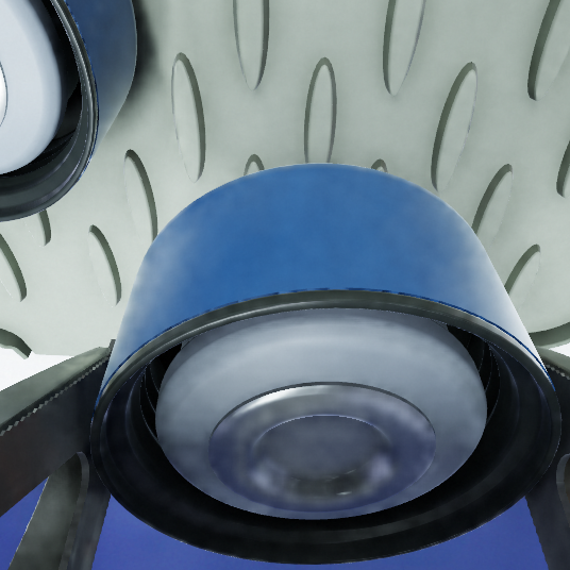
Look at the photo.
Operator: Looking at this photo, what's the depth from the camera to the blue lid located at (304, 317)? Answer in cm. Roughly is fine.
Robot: Roughly 6 centimetres from the viewpoint.
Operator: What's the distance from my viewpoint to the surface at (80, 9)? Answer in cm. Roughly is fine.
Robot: Somewhere near 8 centimetres.
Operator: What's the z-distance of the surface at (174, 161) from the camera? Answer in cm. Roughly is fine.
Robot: Depth: 14 centimetres.
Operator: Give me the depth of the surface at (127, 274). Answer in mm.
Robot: 168 millimetres.
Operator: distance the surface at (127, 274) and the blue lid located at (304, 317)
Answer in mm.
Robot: They're about 118 millimetres apart.
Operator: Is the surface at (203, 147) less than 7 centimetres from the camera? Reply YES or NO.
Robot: NO
